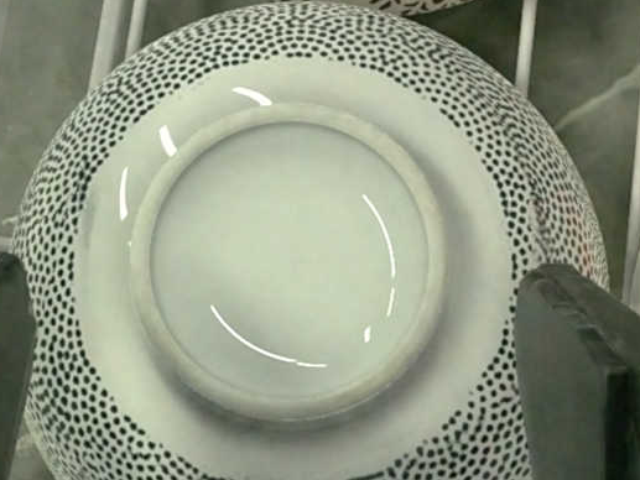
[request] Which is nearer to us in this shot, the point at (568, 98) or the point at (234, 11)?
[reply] the point at (234, 11)
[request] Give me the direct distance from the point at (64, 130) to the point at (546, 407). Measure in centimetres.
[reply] 10.9cm
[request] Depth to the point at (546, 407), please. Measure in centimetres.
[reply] 13.4cm
